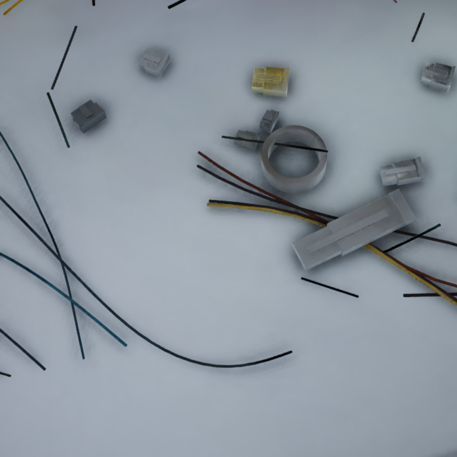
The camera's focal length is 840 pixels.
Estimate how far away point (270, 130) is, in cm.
59.4
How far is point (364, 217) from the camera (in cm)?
56.2
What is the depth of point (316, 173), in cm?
56.9
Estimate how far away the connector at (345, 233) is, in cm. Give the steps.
Physical size ≈ 8.2 cm
Edges: (298, 257), (407, 204)
Size in pixels = √((407 - 298)² + (257 - 204)²) = 121 px
Distance from the camera = focal length × physical size / size in pixels = 840 × 8.2 / 121 = 56.9 cm
